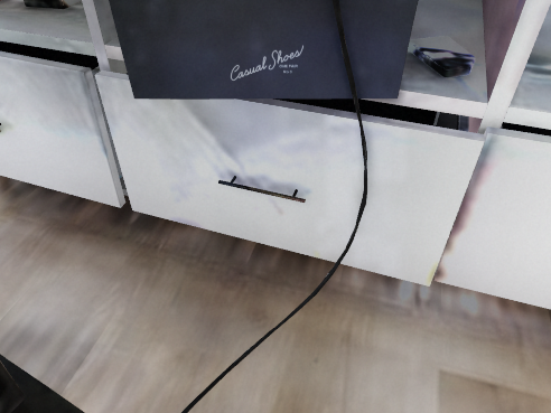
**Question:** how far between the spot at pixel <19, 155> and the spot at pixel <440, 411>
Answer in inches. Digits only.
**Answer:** 32.2

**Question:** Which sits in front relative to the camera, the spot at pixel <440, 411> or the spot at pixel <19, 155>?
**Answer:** spot at pixel <440, 411>

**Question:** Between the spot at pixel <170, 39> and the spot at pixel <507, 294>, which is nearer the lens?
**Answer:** spot at pixel <170, 39>

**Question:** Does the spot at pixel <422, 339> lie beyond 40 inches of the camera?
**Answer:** No.

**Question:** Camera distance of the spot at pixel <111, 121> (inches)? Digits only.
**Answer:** 26.1

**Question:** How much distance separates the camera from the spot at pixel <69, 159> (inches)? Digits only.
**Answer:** 29.6

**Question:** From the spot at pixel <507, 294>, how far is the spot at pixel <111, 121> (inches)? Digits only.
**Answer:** 25.1

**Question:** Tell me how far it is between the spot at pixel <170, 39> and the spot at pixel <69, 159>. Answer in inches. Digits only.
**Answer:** 15.7

